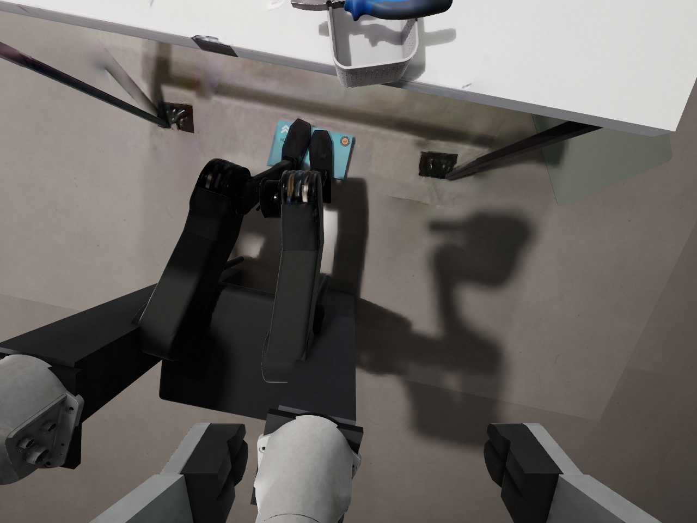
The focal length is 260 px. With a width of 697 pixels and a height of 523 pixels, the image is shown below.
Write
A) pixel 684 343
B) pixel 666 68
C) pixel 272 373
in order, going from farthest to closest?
pixel 684 343 → pixel 272 373 → pixel 666 68

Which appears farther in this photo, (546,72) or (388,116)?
(388,116)

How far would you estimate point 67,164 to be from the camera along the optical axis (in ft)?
3.477

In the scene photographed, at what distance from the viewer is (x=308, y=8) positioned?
0.827ft

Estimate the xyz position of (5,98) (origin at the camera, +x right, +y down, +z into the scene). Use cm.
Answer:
(-132.7, -63.1, 101.5)

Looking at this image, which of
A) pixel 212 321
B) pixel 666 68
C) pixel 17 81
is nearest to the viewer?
pixel 666 68

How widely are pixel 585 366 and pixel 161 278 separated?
1676mm

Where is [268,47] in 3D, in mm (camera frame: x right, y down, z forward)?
(-95, -253, 310)

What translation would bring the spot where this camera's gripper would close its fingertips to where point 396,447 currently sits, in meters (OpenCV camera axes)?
(0.234, 0.866, 1.215)

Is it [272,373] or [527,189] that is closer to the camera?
[272,373]

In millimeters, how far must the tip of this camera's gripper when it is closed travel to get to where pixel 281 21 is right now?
409

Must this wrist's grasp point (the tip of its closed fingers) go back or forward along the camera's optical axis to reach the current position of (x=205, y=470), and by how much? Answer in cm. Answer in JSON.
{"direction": "back", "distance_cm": 2.0}

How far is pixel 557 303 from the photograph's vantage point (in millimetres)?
1140

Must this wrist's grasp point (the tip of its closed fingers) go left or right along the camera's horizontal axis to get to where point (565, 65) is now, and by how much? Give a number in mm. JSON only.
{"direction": "right", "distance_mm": 250}

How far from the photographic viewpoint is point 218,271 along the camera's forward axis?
669mm

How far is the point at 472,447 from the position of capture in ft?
4.243

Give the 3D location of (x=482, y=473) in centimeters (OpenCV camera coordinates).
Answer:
(67.7, 106.8, 132.3)

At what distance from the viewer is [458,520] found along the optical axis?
1385mm

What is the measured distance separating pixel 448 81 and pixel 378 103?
784mm

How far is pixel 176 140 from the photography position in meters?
1.035

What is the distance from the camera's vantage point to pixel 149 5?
0.304m

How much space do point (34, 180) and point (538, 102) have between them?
1.703 meters

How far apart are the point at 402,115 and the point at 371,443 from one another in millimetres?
1490

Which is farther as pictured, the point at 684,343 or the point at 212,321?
the point at 684,343

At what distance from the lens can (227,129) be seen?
102.4 centimetres

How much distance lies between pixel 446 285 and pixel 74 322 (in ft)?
3.807

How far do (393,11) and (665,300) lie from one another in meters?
1.646
